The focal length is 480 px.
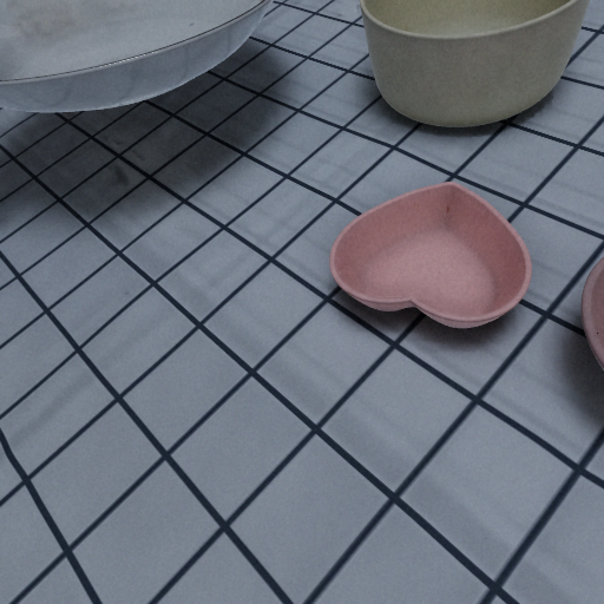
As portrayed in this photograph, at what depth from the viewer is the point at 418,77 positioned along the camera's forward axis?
0.231 meters

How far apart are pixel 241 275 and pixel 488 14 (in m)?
0.220

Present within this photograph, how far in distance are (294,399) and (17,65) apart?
10.37 inches

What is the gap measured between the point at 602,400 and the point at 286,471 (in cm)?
11.3

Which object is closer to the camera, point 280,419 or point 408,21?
point 280,419

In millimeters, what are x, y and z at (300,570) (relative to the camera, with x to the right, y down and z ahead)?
(-1, 87, 156)

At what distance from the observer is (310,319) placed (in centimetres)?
21.0

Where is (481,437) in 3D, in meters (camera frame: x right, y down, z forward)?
(0.062, 0.046, 0.166)

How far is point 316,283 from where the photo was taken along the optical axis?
22.0 centimetres

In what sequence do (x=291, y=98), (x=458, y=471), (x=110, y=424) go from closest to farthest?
(x=458, y=471) < (x=110, y=424) < (x=291, y=98)

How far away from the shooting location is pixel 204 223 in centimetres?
25.7

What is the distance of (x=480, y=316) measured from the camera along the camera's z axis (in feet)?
0.550

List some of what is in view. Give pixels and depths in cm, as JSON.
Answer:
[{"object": "pink heart dish", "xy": [383, 247], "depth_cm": 21.5}]

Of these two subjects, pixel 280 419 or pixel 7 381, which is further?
pixel 7 381

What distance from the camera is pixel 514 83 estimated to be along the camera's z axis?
0.225 metres

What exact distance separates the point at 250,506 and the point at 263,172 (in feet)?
0.582

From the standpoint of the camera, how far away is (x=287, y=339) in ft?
0.678

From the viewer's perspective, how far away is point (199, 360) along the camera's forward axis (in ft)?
0.691
